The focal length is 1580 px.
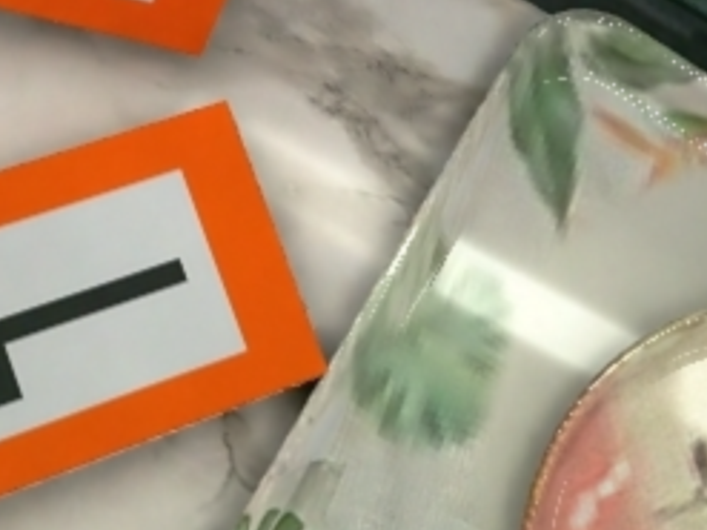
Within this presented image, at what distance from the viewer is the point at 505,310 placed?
0.572 m

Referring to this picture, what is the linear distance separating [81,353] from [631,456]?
19.8 centimetres

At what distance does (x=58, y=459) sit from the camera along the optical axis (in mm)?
507

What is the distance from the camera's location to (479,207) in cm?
57.6

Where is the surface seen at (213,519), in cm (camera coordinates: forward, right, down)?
(54.0, -4.8, 8.6)

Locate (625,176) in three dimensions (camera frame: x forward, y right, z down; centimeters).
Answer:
(59.2, 10.2, -3.3)

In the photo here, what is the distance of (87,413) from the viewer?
1.679ft

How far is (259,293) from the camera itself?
0.531 meters

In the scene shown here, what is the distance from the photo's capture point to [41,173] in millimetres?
521

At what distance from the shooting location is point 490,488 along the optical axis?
0.560 meters

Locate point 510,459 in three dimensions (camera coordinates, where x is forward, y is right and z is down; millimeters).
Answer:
(563, 56, 69)

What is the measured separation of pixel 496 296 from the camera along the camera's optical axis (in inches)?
22.53

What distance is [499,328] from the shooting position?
57.0 centimetres
